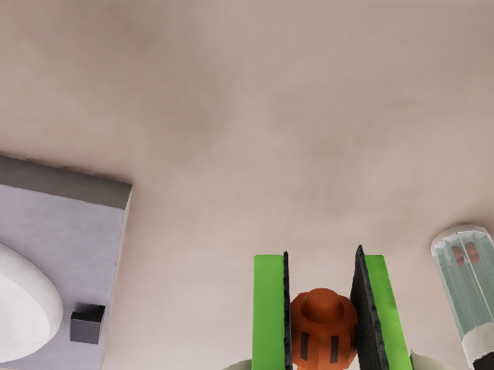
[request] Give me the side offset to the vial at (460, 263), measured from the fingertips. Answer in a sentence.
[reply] The lateral move that lines the hand up with the vial is 0.065 m right.
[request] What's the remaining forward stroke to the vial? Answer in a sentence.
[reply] The forward offset of the vial from the gripper's fingertips along the approach axis is 0.049 m.
